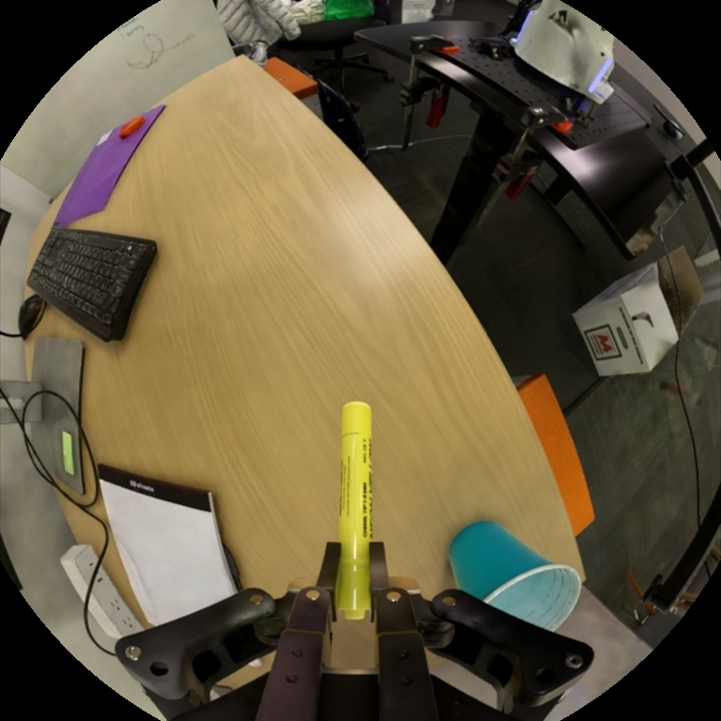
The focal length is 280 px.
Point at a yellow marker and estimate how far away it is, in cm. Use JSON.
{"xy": [351, 517], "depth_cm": 12.2}
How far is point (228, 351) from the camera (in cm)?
26.3
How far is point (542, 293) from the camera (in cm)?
101.3
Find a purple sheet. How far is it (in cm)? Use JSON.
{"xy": [103, 175], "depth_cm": 30.9}
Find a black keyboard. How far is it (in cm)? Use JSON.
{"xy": [94, 278], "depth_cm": 26.1}
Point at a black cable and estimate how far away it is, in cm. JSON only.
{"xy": [104, 551], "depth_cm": 19.0}
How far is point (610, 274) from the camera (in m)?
1.00
